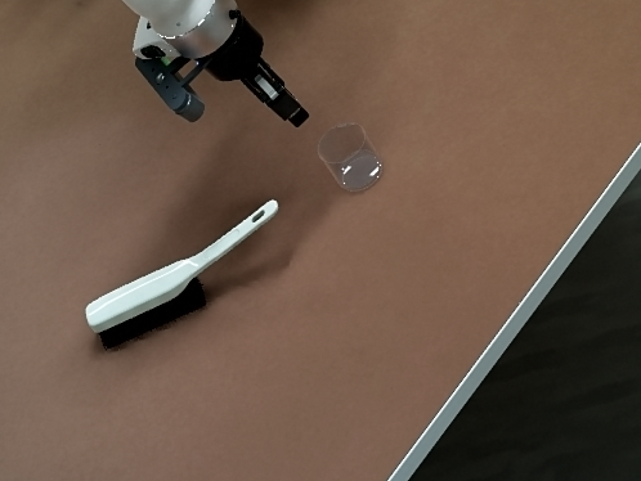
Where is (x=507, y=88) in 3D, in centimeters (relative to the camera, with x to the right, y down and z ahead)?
(22.4, -18.3, 340.4)

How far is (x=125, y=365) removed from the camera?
3.387 m

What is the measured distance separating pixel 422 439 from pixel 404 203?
1.123ft

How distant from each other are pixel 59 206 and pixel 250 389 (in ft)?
1.499

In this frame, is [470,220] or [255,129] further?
[255,129]

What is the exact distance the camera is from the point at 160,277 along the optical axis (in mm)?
3370

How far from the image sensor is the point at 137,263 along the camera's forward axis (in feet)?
11.428

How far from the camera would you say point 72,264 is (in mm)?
3528

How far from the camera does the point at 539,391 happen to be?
399.9cm

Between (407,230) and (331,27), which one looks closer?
(407,230)

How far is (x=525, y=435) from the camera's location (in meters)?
3.963

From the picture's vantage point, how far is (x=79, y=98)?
3710 mm

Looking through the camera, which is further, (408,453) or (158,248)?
(158,248)

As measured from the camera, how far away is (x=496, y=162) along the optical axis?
333.9cm

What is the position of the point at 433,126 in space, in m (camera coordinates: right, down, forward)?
(0.135, -0.137, 3.416)

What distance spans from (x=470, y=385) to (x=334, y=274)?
0.836ft

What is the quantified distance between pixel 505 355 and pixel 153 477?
3.045ft
